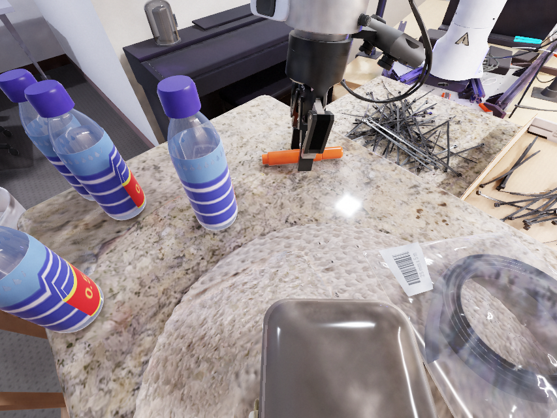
[request] How far away from the viewer does the chair at (x=32, y=400) sit in cm? Just the number.
[reply] 35.0
[request] Estimate the camera's range to pixel (x=511, y=137). Answer in cm. Just the number.
[reply] 64.0
[request] What's the range from the camera to the transparent domed cylinder at (x=166, y=28) in cm? Just the number.
[reply] 120.5
[request] How much distance separates the camera from pixel (x=204, y=181) in cm? Just the number.
[reply] 27.5
[request] Which is nearer to us in this shot, pixel (x=138, y=333) or pixel (x=361, y=223)?
[reply] pixel (x=138, y=333)
[request] Pixel (x=168, y=74): more than 170 cm from the lens or not?
[reply] No
